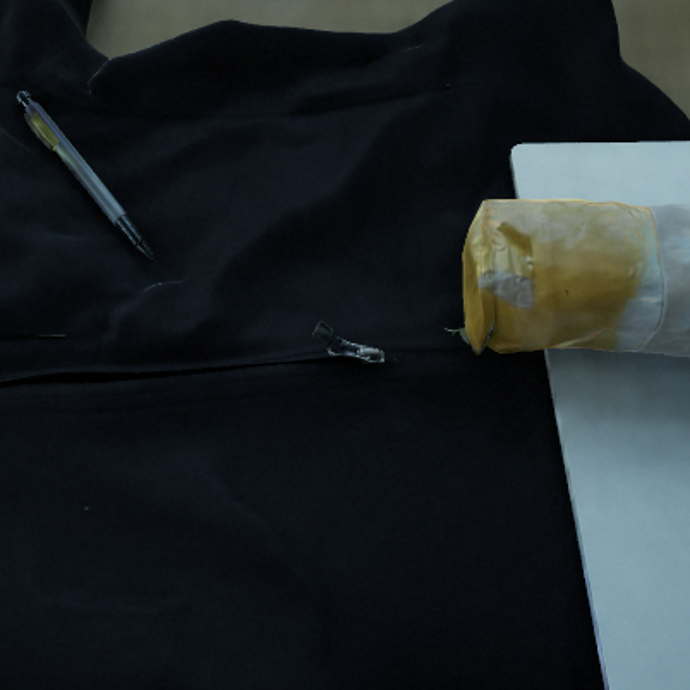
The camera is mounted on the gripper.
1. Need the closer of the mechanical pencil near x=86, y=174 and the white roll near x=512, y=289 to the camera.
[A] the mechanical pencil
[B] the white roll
B
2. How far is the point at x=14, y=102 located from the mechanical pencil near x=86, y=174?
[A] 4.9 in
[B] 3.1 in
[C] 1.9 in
B
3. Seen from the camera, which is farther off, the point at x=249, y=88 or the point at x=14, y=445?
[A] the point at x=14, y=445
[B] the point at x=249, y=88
B
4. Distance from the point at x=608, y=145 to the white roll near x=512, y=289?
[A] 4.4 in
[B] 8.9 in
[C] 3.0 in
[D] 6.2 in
D
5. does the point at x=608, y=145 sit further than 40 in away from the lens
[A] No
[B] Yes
A
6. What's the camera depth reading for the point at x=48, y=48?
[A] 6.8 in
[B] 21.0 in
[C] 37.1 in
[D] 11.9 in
B
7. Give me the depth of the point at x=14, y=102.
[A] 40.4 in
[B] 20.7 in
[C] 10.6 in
B
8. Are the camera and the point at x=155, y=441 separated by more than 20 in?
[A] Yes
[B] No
B
